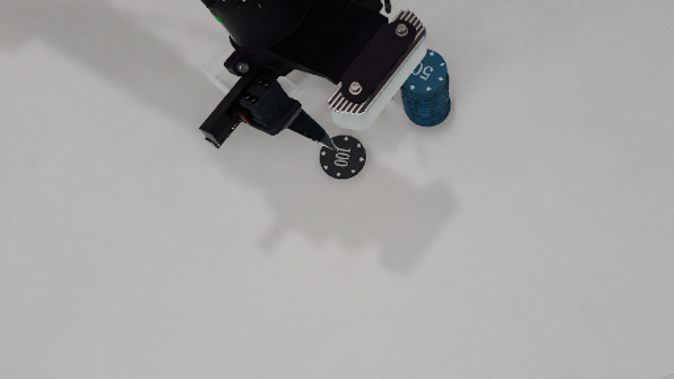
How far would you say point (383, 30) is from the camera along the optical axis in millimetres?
439

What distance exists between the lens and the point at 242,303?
23.48 inches

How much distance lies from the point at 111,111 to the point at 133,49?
62 millimetres

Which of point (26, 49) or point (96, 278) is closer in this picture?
point (96, 278)

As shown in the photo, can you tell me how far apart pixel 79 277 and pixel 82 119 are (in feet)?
0.465

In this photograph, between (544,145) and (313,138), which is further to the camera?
(544,145)

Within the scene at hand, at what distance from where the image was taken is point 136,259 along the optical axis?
617 millimetres

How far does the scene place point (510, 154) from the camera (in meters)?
0.614

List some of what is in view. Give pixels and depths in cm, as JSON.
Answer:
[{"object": "black chip", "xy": [349, 154], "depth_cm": 62.4}]

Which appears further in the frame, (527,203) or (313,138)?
(527,203)

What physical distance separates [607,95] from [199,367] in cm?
39.4

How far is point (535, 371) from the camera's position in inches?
21.96

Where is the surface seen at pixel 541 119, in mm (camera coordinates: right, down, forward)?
(168, -58, 621)

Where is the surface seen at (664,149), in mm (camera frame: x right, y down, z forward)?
(260, -32, 603)

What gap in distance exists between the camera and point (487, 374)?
0.561 meters

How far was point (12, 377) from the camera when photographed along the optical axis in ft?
1.955

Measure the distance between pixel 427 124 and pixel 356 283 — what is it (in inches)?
5.68

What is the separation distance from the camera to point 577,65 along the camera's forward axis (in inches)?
24.95
